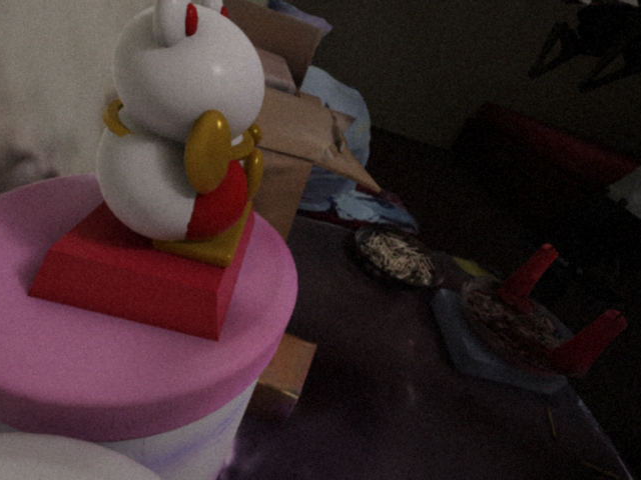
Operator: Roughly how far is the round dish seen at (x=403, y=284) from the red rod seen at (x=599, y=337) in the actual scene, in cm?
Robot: About 20.2 cm.
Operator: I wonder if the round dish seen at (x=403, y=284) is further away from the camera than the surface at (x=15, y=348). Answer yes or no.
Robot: Yes.
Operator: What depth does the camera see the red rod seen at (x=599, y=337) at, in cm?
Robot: About 35.6 cm.
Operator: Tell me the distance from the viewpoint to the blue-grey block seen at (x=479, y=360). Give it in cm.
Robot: About 37.8 cm.
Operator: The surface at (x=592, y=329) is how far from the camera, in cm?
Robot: About 36.1 cm.
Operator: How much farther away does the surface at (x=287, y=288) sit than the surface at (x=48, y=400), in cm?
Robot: About 6.1 cm.
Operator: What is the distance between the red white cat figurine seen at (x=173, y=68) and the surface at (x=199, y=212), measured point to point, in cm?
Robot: About 3.8 cm.
